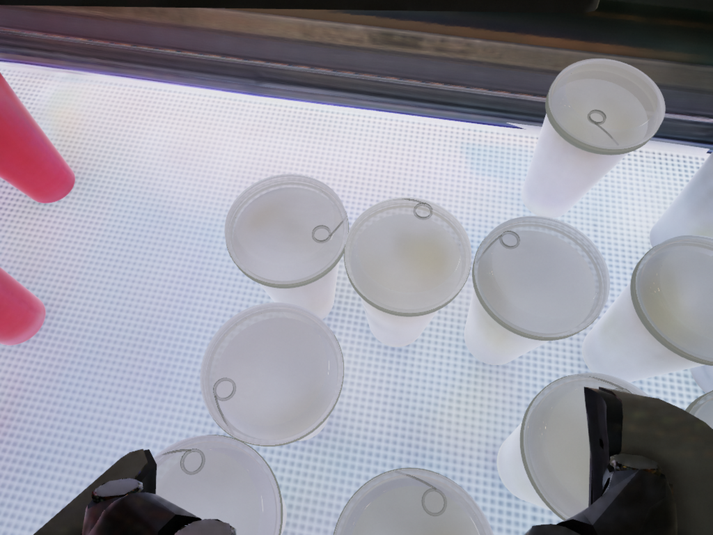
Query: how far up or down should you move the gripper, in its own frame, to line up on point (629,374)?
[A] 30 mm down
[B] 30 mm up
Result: [A]
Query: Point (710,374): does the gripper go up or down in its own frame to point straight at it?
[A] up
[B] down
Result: [B]
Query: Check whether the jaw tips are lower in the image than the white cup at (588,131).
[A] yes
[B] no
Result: [A]
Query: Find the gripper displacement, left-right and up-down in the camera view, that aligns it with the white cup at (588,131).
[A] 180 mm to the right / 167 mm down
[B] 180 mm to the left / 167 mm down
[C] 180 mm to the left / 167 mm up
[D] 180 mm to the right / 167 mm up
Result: [D]
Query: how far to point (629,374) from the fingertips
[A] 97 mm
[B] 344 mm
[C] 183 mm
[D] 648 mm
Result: [B]
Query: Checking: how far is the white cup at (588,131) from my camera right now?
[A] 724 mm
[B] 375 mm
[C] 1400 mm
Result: [B]
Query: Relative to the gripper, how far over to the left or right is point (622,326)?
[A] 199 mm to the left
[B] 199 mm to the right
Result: [B]
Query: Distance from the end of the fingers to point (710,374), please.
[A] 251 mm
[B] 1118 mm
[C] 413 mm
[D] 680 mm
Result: [C]
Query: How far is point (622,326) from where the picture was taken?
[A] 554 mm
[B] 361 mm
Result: [B]
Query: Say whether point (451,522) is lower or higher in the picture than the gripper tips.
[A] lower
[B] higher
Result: [A]
